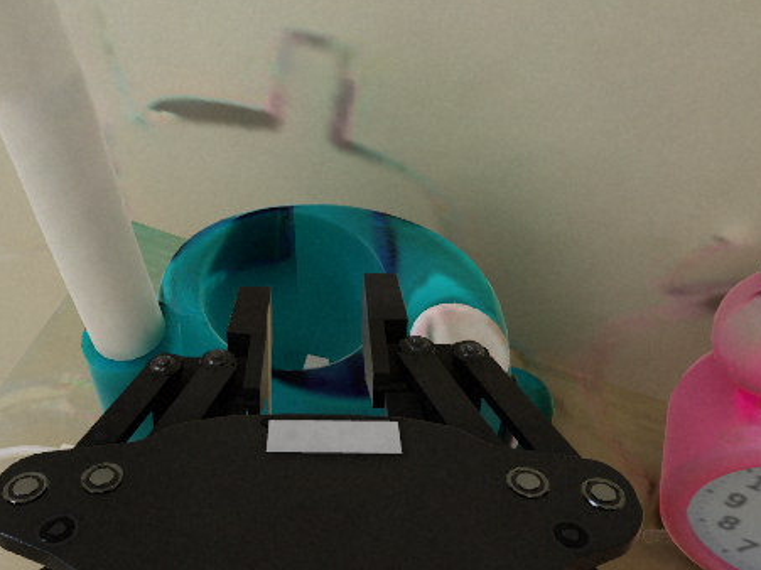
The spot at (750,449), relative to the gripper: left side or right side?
right

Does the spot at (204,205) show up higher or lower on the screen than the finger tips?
higher

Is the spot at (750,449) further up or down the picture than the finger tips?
down

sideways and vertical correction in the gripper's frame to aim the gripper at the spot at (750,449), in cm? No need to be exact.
right 11 and down 5

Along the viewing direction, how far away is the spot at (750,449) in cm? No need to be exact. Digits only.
20

